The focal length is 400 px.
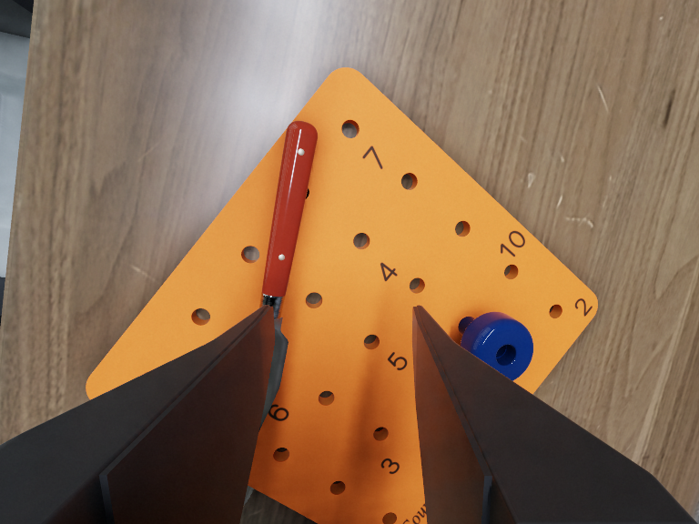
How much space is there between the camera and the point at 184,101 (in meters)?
0.196

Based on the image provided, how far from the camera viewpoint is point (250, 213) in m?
0.198

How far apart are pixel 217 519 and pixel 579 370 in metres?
0.244

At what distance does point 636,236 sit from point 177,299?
0.886ft

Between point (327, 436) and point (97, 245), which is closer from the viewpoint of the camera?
point (97, 245)

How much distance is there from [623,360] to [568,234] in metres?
0.100

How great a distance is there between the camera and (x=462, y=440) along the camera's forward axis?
0.197ft

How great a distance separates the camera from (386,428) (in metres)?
0.228

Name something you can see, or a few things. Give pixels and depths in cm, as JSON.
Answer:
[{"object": "knife", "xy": [294, 152], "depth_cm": 18.5}]

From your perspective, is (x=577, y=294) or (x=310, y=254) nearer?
(x=310, y=254)

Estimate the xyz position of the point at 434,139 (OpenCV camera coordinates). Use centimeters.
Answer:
(4.7, -6.6, 21.3)

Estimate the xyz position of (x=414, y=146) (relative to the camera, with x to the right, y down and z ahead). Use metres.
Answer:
(0.034, -0.059, 0.203)

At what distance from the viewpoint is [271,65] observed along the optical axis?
197 millimetres

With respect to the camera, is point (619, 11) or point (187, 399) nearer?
point (187, 399)

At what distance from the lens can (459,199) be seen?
21.0 centimetres

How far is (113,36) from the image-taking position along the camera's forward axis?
188 mm

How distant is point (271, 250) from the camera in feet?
0.639

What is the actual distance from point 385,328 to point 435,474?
0.445ft
